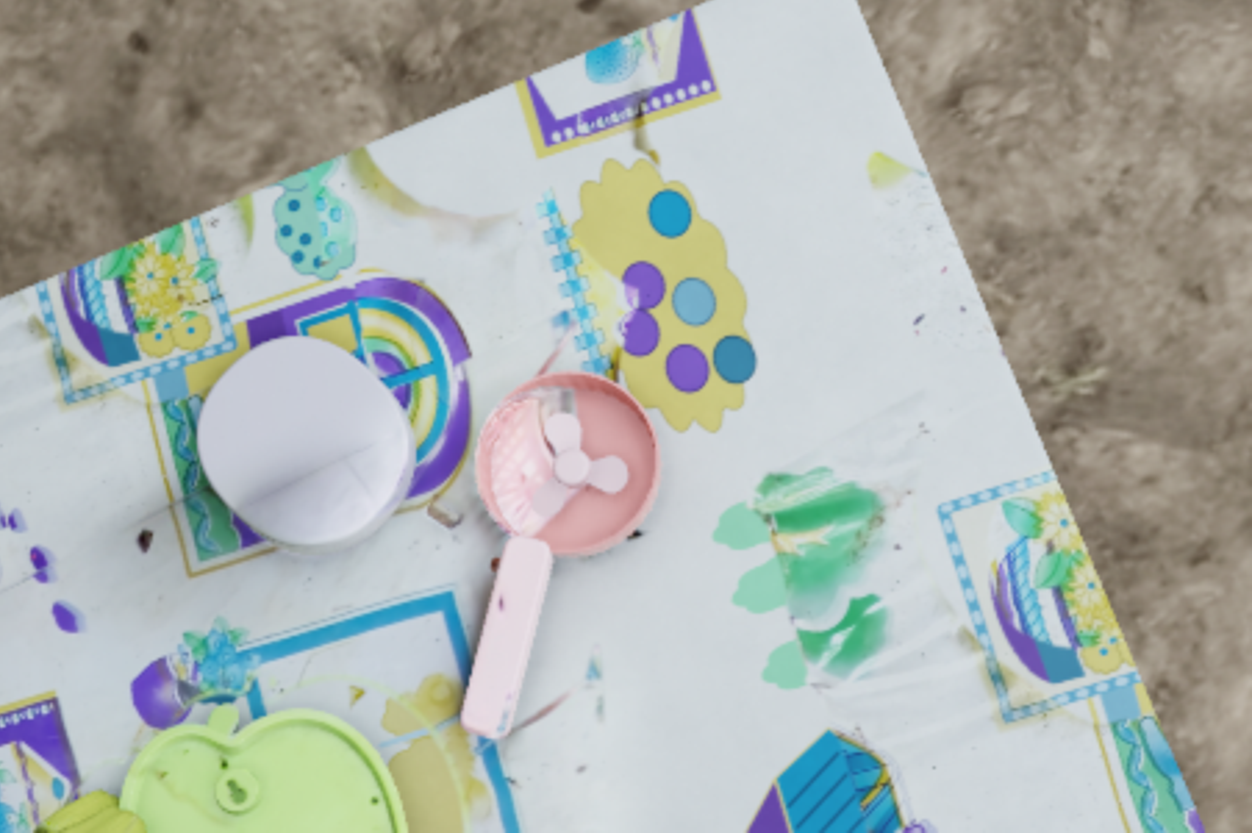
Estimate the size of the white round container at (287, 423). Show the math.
True size ≈ 13.0 cm
Edges: (229, 369), (382, 523)
Apparent size = sqrt((382 - 229)^2 + (523 - 369)^2) = 217 px
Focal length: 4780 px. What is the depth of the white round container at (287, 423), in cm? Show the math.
Distance = focal length * true size / apparent size = 4780 * 13.0 / 217 = 286.4 cm
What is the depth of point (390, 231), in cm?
280.7
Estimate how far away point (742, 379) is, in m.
2.739
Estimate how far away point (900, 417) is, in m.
2.713
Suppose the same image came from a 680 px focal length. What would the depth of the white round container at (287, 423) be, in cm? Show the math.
Distance = focal length * true size / apparent size = 680 * 13.0 / 217 = 40.7 cm
